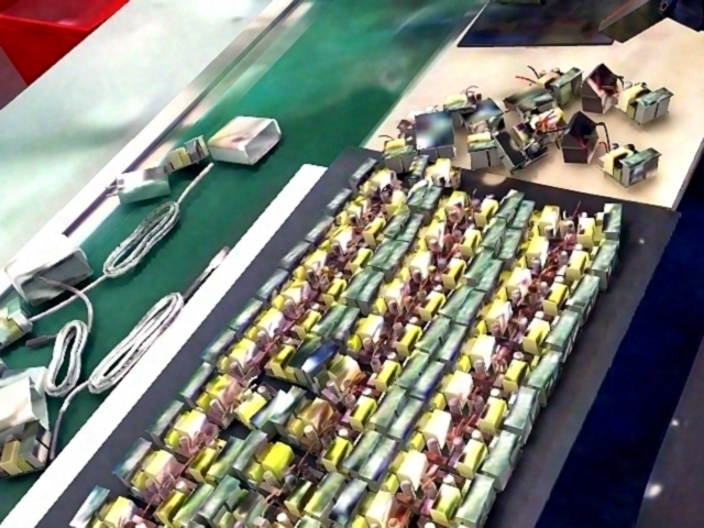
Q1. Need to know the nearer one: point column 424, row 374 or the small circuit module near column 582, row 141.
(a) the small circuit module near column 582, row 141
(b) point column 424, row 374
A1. b

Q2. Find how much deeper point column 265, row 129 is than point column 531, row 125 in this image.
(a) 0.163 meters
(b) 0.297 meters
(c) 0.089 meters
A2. a

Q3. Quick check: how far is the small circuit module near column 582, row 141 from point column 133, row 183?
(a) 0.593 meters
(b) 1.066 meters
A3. a

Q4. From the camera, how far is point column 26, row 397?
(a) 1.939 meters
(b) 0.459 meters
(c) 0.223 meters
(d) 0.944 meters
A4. d

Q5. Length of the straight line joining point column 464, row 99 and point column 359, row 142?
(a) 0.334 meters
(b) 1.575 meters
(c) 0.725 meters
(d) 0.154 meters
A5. d

